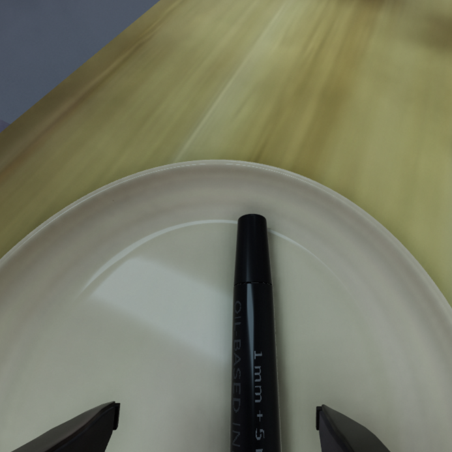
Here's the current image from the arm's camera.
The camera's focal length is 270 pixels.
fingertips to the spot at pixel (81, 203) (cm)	7.2 left, 4.5 up and 6.2 forward
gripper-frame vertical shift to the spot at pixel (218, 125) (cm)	9.3 up
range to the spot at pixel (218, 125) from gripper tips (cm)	14.8
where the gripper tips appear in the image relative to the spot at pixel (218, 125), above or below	below
